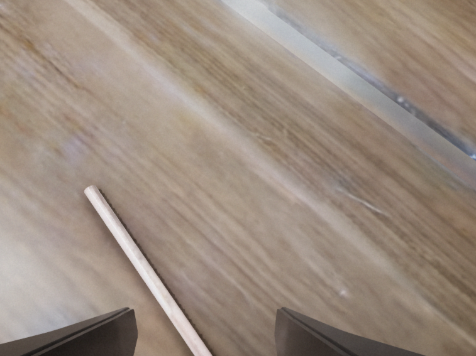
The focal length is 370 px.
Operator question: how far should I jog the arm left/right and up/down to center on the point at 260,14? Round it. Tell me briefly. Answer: The move is 0.03 m to the right and 0.06 m up.
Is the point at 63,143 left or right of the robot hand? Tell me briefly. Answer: Easy: left.
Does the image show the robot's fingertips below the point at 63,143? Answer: Yes.
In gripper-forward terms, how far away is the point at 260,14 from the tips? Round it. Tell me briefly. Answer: About 0.19 m.
